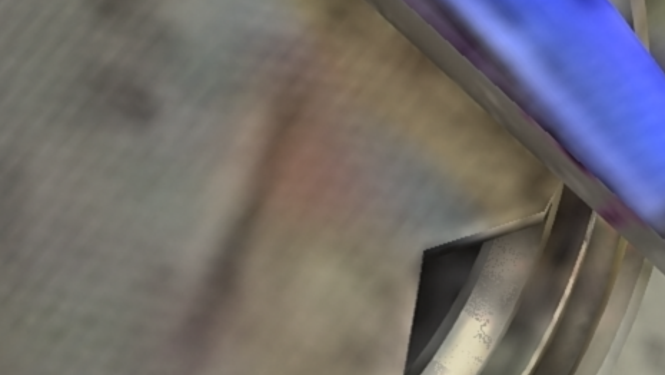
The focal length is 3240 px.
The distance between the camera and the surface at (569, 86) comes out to 32.5 cm.
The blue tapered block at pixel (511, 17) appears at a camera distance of 32.7 cm.
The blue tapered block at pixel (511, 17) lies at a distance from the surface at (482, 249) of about 2.4 cm.
